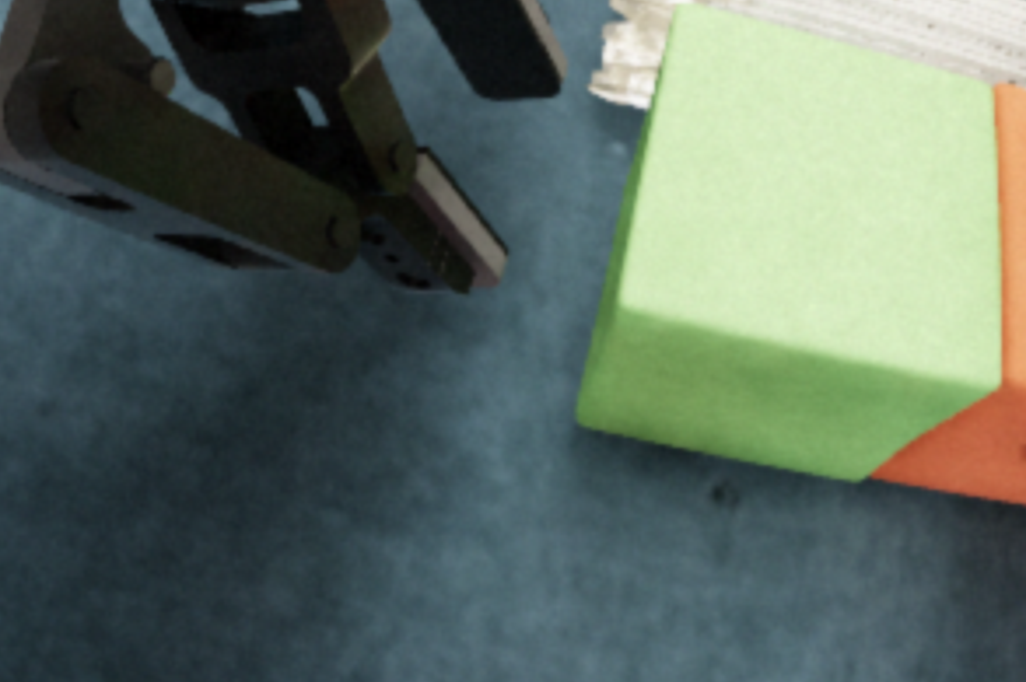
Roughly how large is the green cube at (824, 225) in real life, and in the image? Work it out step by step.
Physical size ≈ 9.2 cm
Edge pixels: (772, 464), (864, 49)
Size in pixels = √((864 − 772)² + (464 − 49)²) = 425 px
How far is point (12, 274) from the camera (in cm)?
21.3
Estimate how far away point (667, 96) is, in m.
0.179
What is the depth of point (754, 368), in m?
0.169
